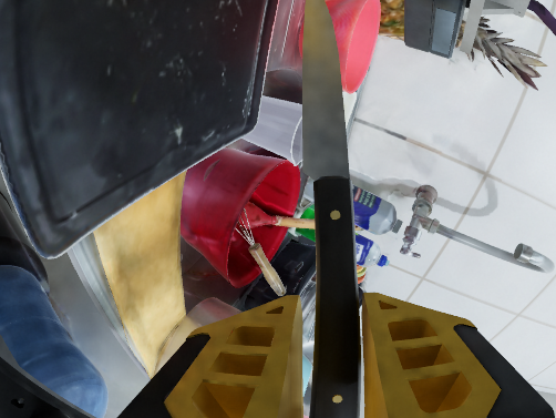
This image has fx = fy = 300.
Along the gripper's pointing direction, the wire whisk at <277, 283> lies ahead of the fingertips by 311 mm.
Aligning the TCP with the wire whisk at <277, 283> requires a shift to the left.
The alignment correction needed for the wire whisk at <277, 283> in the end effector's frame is 81 mm to the left and 298 mm down.
